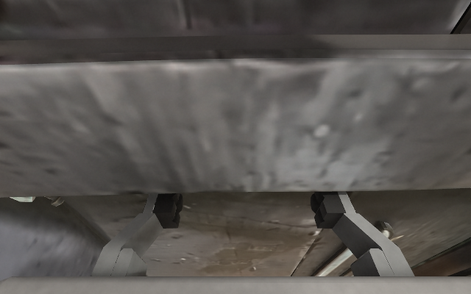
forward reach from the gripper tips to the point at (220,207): 1.1 centimeters
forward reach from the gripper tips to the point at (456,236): 1.4 centimeters
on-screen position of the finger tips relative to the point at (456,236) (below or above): above
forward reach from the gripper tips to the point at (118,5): 1.1 centimeters
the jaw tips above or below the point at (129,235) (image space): above
